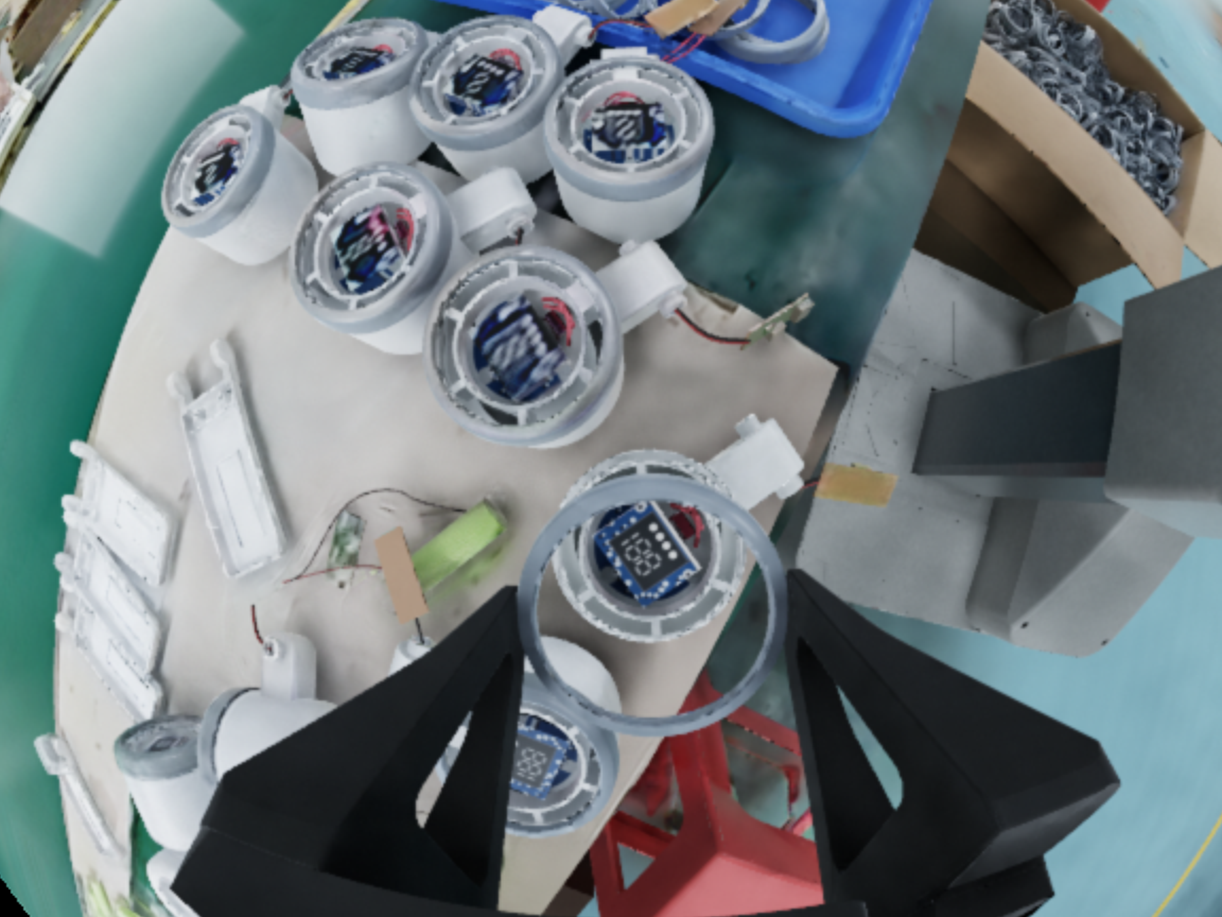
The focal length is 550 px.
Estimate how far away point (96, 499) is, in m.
0.184
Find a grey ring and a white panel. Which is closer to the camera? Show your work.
Grey ring: pixel (590, 714), depth ≈ 10.6 cm
White panel: pixel (136, 690), depth ≈ 18.1 cm
Compare the depths: 10.6 < 18.1
Answer: grey ring
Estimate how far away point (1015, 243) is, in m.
0.811
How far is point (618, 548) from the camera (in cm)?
15.2
